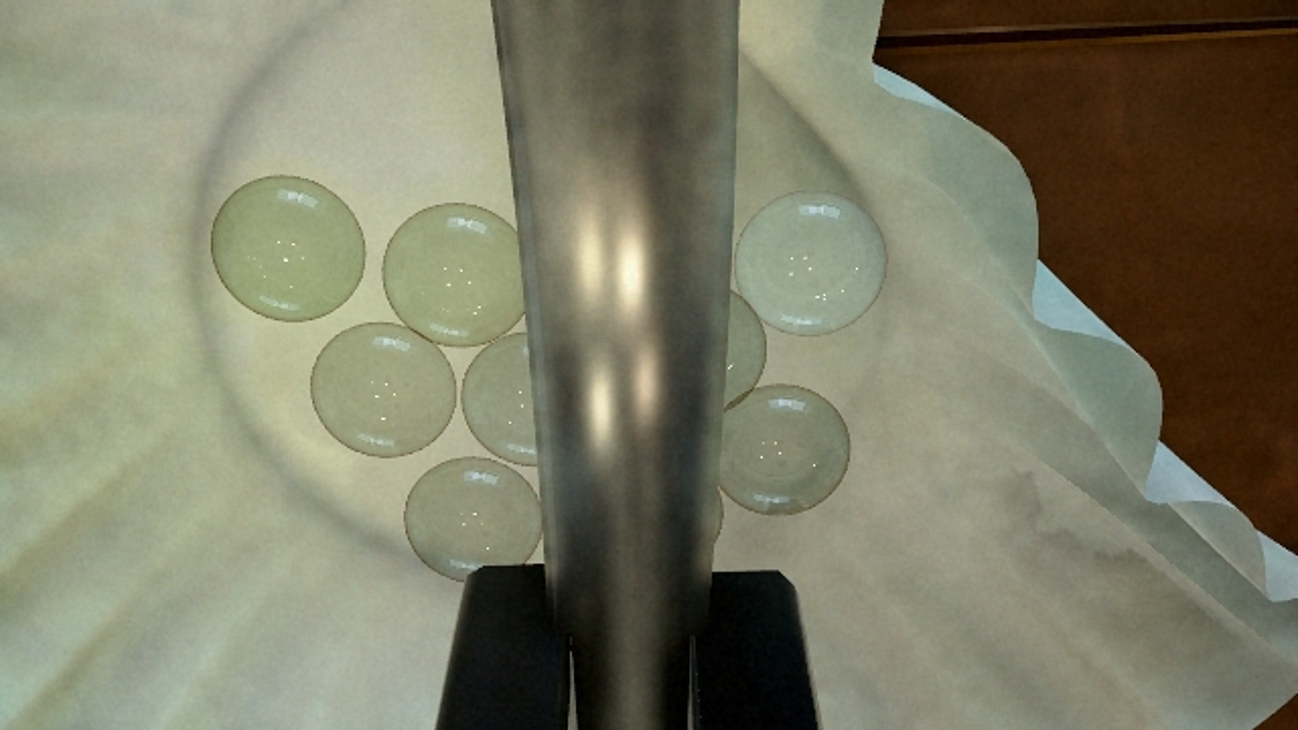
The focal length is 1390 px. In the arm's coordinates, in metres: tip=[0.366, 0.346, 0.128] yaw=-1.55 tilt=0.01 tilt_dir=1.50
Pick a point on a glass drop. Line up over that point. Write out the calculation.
Glass drop: pixel (810, 274)
Going straight down, the gripper lands at: (646, 230)
Error right in the image ≈ 0.019 m
Error up in the image ≈ -0.004 m
Image right, in the arm's axes = (cos(yaw), sin(yaw)) = (cos(-1.55), sin(-1.55)) = (0.021, -1.000)
Image up, in the arm's axes = (-sin(yaw), cos(yaw)) = (1.000, 0.021)
Move = error right * image right + error up * image up = 0.019 * (0.021, -1.000) + (-0.004) * (1.000, 0.021) = (-0.004, -0.019) m
New position = tip + move = (0.366, 0.346) + (-0.004, -0.019) = (0.362, 0.327) m
Length of the move = sqrt((-0.004)^2 + (-0.019)^2) = 0.019 m
Lined up before the move (within 0.02 m)? 0.019 < 0.02, so yes
